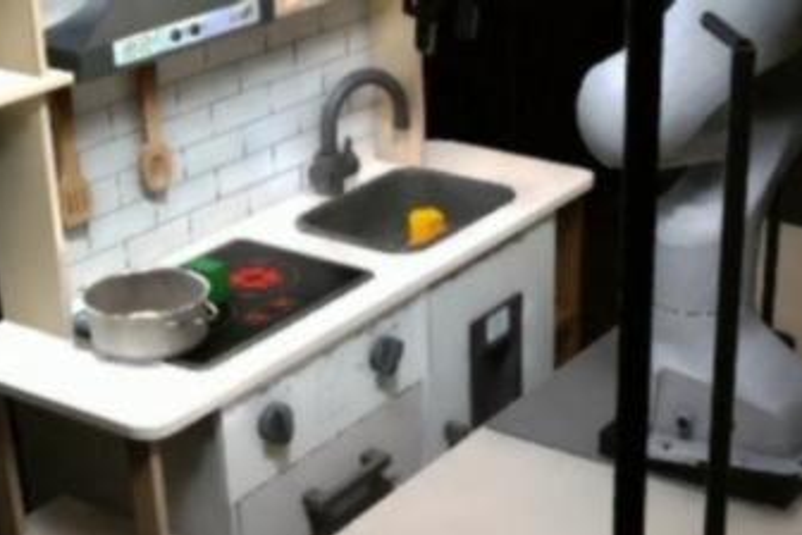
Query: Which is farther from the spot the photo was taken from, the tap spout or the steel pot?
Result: The tap spout
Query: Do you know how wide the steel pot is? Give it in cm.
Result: Around 11 centimetres
